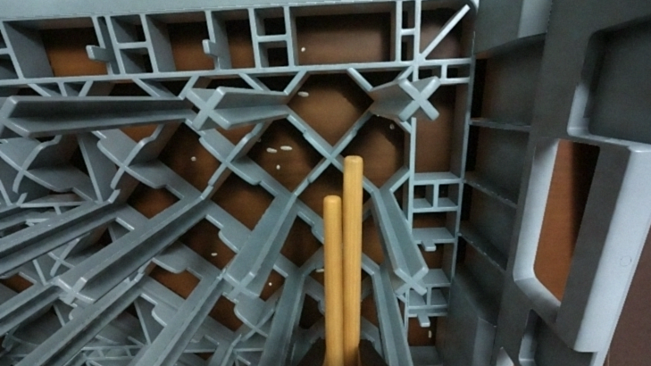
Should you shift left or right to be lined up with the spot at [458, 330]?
My answer: right.
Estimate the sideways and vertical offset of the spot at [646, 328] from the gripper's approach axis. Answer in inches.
Move the gripper 8.5 inches right and 2.3 inches down.
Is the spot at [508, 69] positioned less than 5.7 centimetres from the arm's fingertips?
No
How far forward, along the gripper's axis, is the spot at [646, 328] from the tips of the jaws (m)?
Approx. 0.074 metres.
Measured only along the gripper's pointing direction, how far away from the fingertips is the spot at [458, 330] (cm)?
I'd say 4.5 centimetres.
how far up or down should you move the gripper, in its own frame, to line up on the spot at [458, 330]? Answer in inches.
The gripper's vertical error to the spot at [458, 330], expressed in its own frame, is 1.4 inches down.
